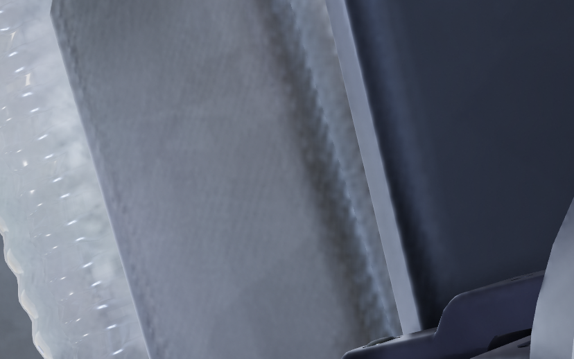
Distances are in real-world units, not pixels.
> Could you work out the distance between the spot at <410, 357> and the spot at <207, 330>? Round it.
about 7 inches
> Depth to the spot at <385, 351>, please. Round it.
about 8 inches
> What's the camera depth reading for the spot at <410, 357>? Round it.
about 8 inches
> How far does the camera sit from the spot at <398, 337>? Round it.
about 9 inches
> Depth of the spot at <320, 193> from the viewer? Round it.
about 14 inches
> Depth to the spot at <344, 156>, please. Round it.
about 14 inches
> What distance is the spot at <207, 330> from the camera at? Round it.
about 15 inches
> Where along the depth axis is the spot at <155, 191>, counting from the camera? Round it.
about 16 inches
